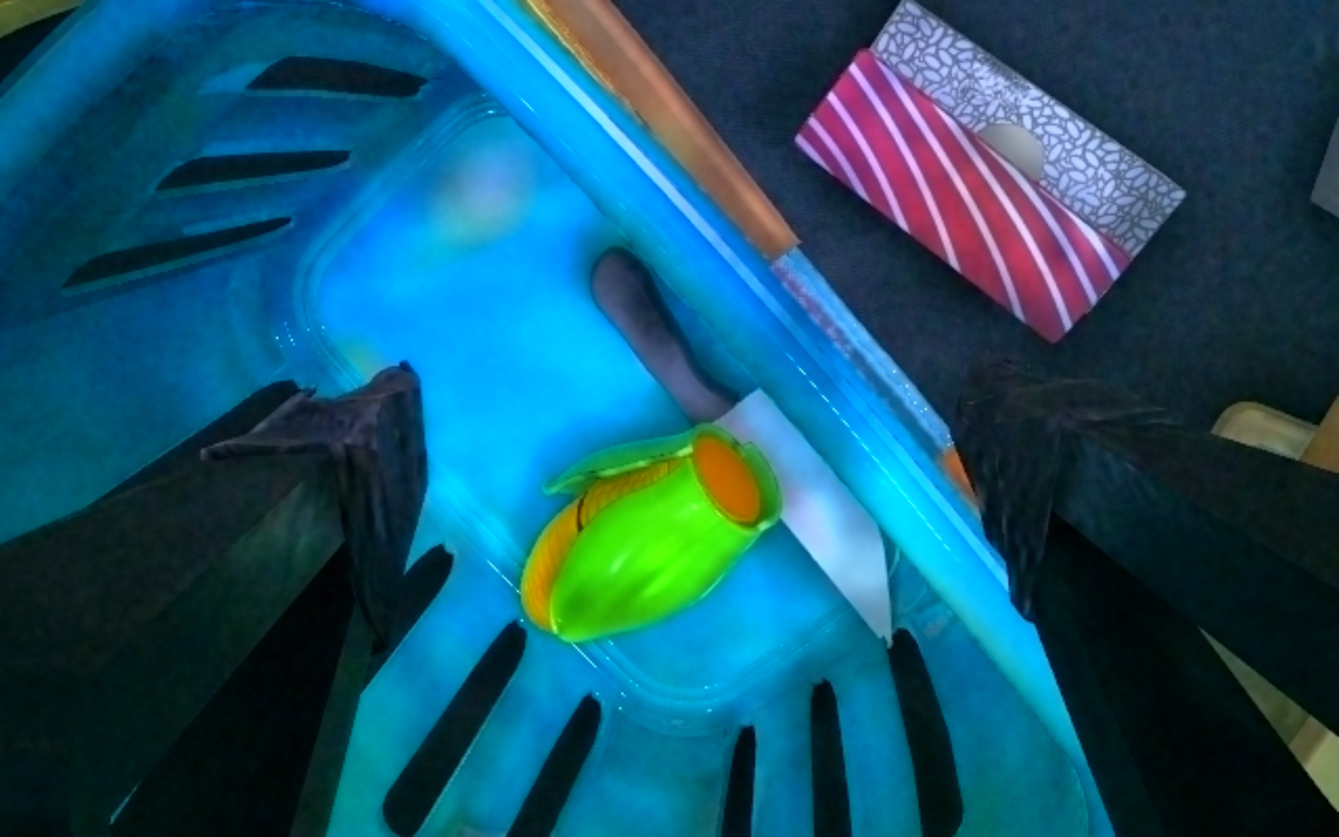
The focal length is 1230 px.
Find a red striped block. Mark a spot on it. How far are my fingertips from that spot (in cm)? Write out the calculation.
Where the fingertips would meet: pixel (687, 385), depth ≈ 14.7 cm
Red striped block: pixel (1011, 218), depth ≈ 27.1 cm
Forward = object depth − fingertip depth = 27.1 − 14.7 = 12.4 cm
Right of the fingertips ≈ 7.3 cm
Down from the fingertips ≈ -4.0 cm
Straight-line distance = √(forward² + right² + down²) = √(12.4² + 7.3² + (-4.0)²) = 14.9 cm
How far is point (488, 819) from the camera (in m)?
0.313
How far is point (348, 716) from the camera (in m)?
0.122
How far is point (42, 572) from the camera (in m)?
0.088
